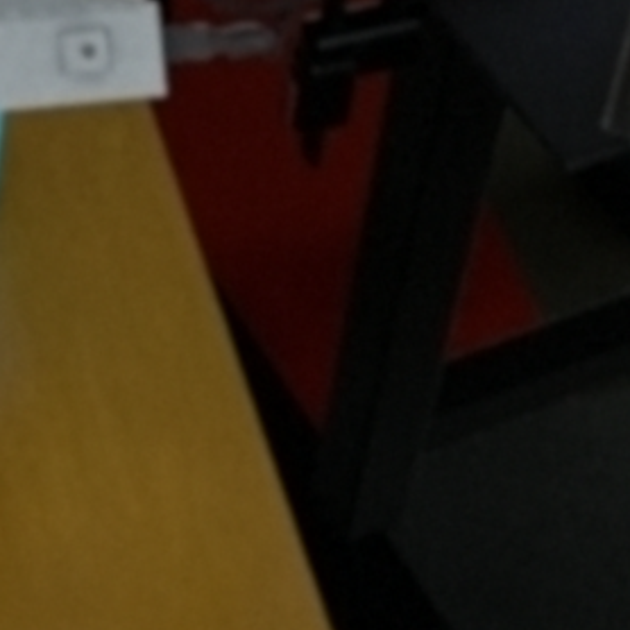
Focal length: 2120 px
Measure point (202, 311) to point (572, 554), straight line. Report lengths in feet. Tell me briefly.
Answer:
Looks like 2.9 feet.
How much more distant than point (202, 311) is point (200, 166)? Report lengths in feet. Tell me briefly.
Answer:
About 3.5 feet further away.
For point (132, 71) and point (433, 75), which is farther from the camera? Answer in a sentence.
Answer:
My answer is point (433, 75).
How far away does point (572, 554) sit from the point where this was shot? Report lengths in feet. Tell me briefly.
Answer:
6.0 feet, roughly.
What's the distance from my viewpoint to point (21, 128)? Report lengths in feet. Answer in a sentence.
Answer:
That's 3.4 feet.
